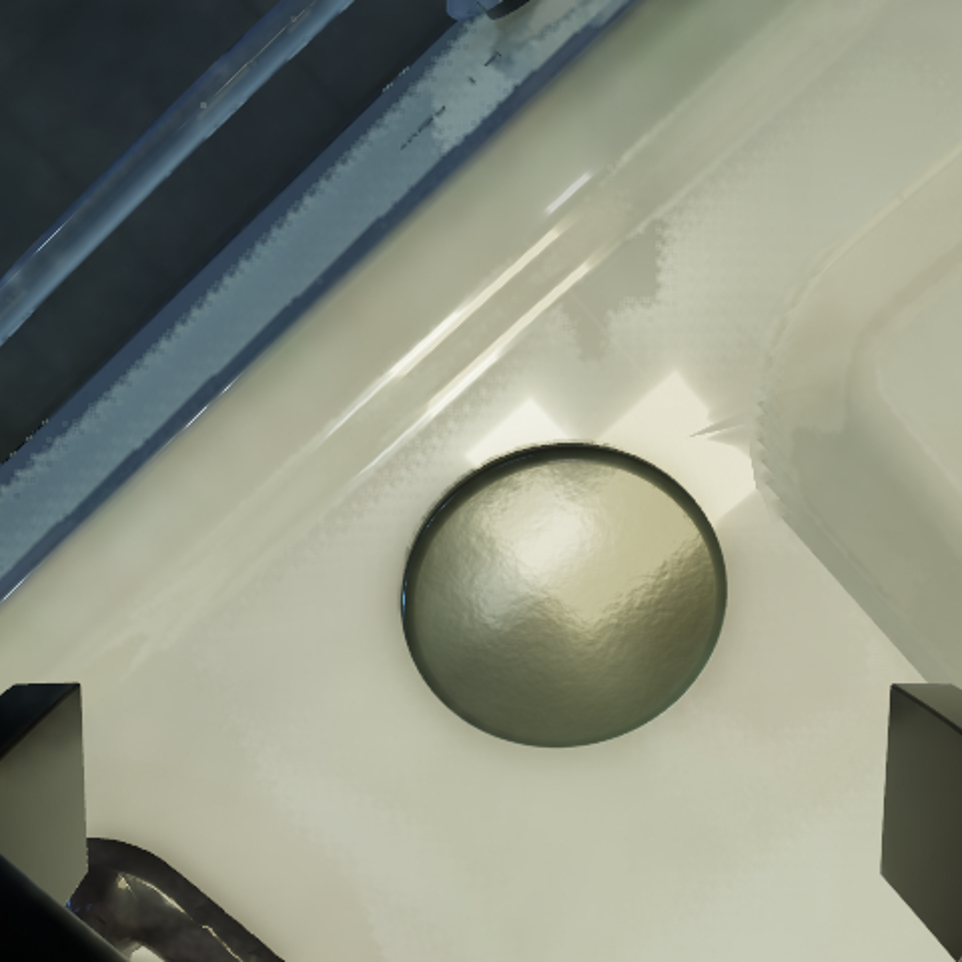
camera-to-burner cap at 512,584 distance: 244 mm.
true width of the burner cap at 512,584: 65 mm.
